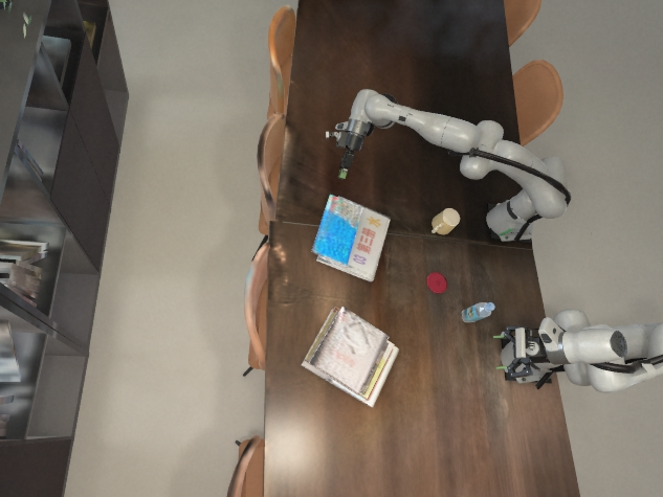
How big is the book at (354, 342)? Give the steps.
True size ≈ 24.3 cm
Endpoints: (333, 379), (367, 322)
Size in pixels = √((367 - 333)² + (379 - 322)²) = 66 px
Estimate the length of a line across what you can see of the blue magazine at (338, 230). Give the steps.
True size ≈ 15.0 cm
Endpoints: (320, 224), (355, 236)
Size in pixels = √((355 - 320)² + (236 - 224)²) = 37 px
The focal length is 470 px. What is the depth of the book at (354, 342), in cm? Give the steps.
Depth = focal length × true size / size in pixels = 470 × 24.3 / 66 = 173.0 cm
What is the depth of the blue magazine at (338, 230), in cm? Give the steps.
Depth = focal length × true size / size in pixels = 470 × 15.0 / 37 = 190.5 cm
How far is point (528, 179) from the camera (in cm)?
170.1
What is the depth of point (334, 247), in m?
1.84
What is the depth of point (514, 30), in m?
2.81
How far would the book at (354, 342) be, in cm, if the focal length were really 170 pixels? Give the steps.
Depth = focal length × true size / size in pixels = 170 × 24.3 / 66 = 62.6 cm
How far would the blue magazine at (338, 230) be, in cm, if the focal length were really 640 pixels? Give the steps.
Depth = focal length × true size / size in pixels = 640 × 15.0 / 37 = 259.5 cm
